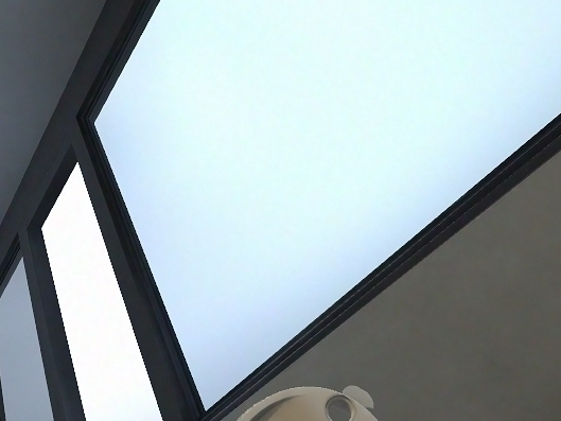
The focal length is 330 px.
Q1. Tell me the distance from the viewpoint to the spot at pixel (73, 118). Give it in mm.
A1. 1579 mm

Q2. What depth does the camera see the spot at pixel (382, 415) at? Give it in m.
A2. 0.620 m

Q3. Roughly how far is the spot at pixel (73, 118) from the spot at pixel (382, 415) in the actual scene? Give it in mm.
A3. 1661 mm

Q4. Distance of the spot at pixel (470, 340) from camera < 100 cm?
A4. yes

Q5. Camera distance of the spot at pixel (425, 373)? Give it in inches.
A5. 22.4 in

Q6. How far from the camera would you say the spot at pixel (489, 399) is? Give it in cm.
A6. 50.7 cm

